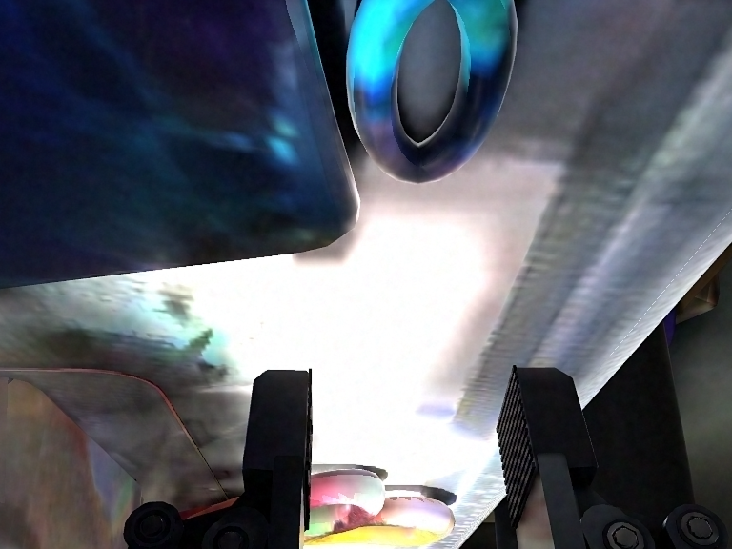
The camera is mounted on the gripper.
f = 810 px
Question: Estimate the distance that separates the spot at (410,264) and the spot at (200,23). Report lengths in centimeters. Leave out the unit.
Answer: 7.9

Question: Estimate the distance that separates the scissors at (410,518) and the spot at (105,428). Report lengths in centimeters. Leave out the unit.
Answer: 12.1

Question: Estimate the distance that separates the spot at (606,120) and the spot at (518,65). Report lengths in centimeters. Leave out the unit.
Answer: 1.7

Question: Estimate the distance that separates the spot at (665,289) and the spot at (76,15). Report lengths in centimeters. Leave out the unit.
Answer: 12.0

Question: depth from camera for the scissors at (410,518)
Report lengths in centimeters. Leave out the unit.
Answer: 30.0

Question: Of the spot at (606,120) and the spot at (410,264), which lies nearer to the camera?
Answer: spot at (606,120)

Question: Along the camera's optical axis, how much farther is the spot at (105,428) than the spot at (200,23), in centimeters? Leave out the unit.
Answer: 16.6

